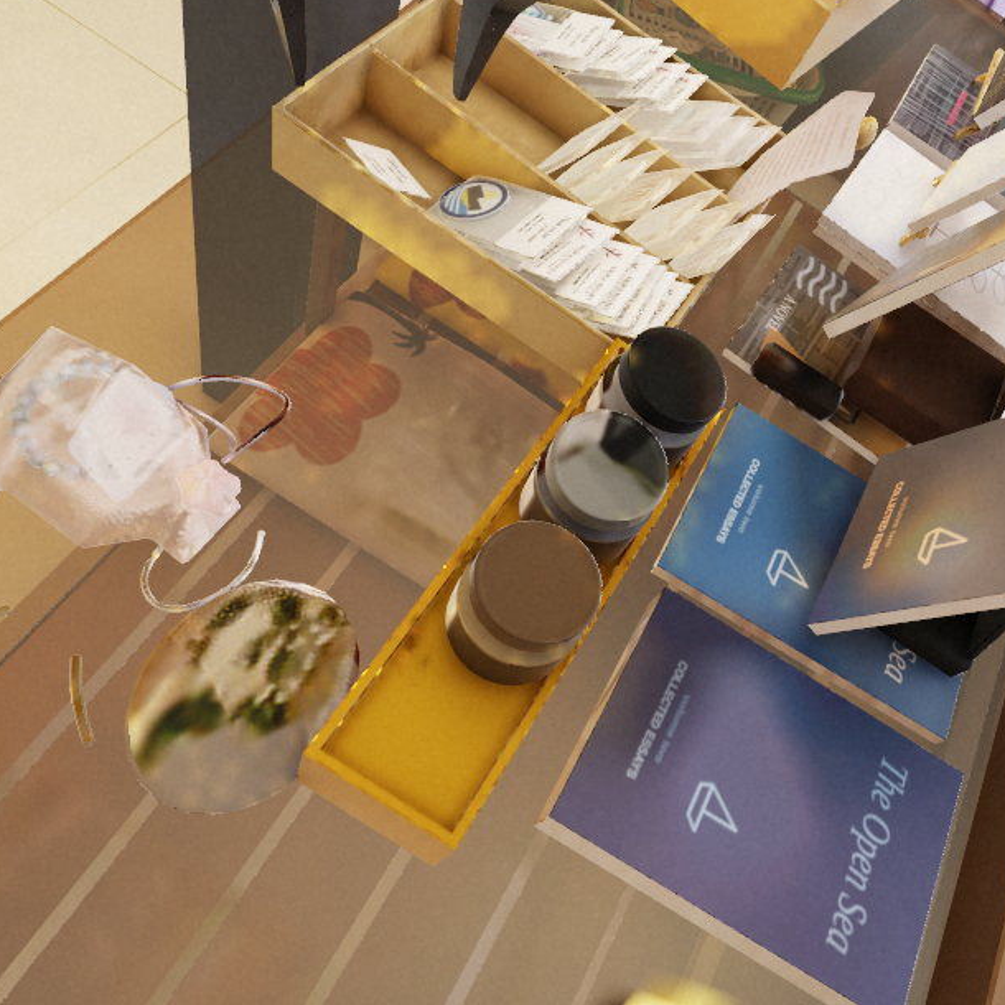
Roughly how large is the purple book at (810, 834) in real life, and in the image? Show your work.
Real size ≈ 20.4 cm
Edges: (596, 704), (929, 906)
Size in pixels = √((929 − 596)² + (906 − 704)²) = 389 px
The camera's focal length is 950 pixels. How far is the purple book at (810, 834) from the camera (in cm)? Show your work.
Distance = focal length × real size ÷ size in pixels = 950 × 20.4 ÷ 389 = 49.8 cm
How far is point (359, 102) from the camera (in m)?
0.64
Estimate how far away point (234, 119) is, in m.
0.95
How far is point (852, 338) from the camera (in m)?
0.70
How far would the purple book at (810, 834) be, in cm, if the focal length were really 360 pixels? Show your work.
Distance = focal length × real size ÷ size in pixels = 360 × 20.4 ÷ 389 = 18.9 cm
